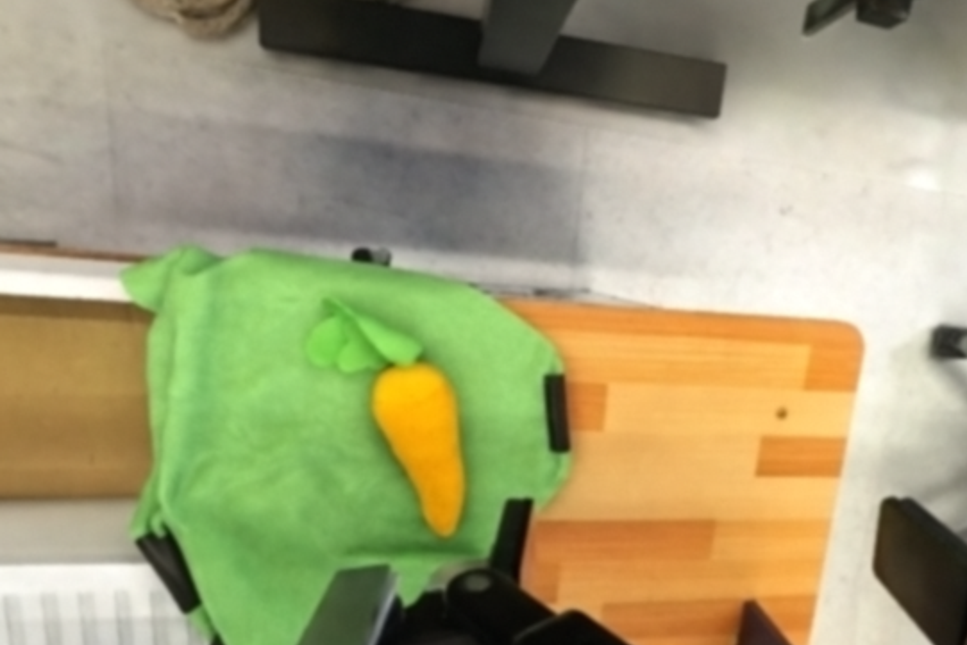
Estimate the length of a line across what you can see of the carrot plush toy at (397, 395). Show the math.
Physical size ≈ 12.7 cm
Edges: (326, 296), (464, 487)
Apparent size = √((464 - 326)² + (487 - 296)²) = 236 px
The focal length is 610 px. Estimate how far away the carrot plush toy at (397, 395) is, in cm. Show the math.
Distance from the camera = focal length · physical size / apparent size = 610 · 12.7 / 236 = 32.8 cm
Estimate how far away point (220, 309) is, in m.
0.321
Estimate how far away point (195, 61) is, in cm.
77.1
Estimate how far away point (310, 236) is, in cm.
84.5
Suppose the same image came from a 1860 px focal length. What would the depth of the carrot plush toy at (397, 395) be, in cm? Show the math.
Distance from the camera = focal length · physical size / apparent size = 1860 · 12.7 / 236 = 100.1 cm
